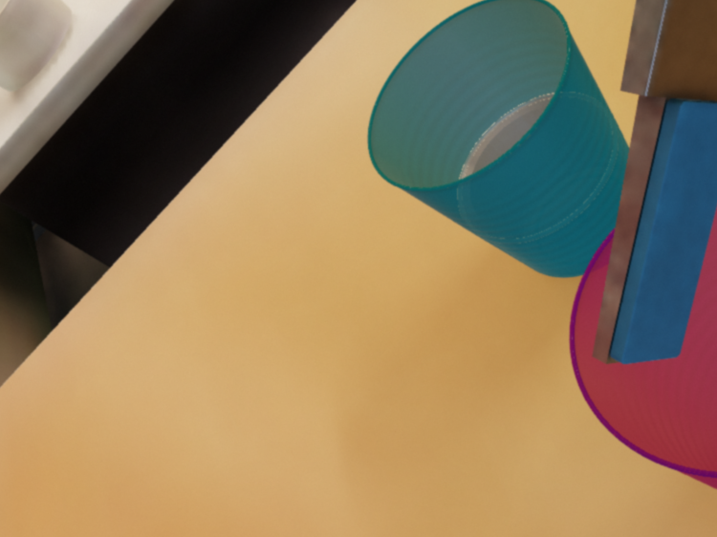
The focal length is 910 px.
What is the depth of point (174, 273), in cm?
50.8
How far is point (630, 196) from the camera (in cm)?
16.3
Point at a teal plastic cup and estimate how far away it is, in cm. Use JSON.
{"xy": [472, 87], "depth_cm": 32.9}
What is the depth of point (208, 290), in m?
0.477
